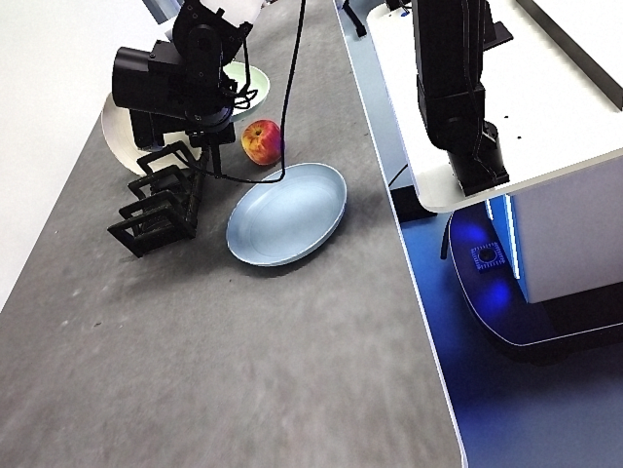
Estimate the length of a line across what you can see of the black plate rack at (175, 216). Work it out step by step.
True size ≈ 16.7 cm
Edges: (141, 257), (179, 168)
Size in pixels = √((179 − 141)² + (257 − 168)²) = 97 px
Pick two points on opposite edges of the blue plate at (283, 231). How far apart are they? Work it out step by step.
True size ≈ 19.4 cm
Edges: (229, 248), (345, 184)
Size in pixels = √((345 − 229)² + (248 − 184)²) = 132 px
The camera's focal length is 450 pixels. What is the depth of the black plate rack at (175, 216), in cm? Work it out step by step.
Depth = focal length × true size ÷ size in pixels = 450 × 16.7 ÷ 97 = 77.5 cm
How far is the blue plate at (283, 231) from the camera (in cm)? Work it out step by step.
Depth = focal length × true size ÷ size in pixels = 450 × 19.4 ÷ 132 = 66.1 cm
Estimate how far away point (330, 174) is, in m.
0.68
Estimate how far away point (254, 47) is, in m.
1.19
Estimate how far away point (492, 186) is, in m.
0.55
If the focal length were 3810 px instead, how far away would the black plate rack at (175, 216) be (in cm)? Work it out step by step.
Depth = focal length × true size ÷ size in pixels = 3810 × 16.7 ÷ 97 = 655.9 cm
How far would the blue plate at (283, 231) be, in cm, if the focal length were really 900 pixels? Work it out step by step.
Depth = focal length × true size ÷ size in pixels = 900 × 19.4 ÷ 132 = 132.3 cm
